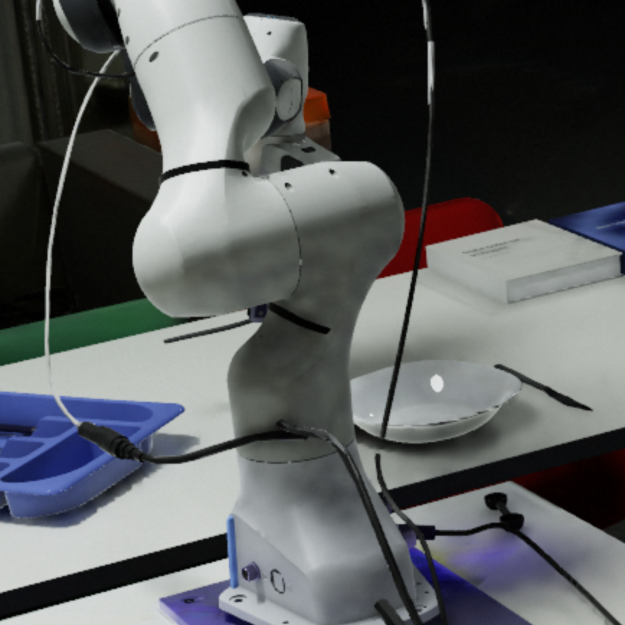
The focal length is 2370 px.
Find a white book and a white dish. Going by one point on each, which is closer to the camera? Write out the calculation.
White book: pixel (497, 265), depth ≈ 319.3 cm
White dish: pixel (416, 408), depth ≈ 277.0 cm
Depths: 277.0 < 319.3
Answer: white dish
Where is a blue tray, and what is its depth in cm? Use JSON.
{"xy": [54, 460], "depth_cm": 266.5}
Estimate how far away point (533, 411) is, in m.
2.731
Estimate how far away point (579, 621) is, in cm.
212.4
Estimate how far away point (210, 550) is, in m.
2.481
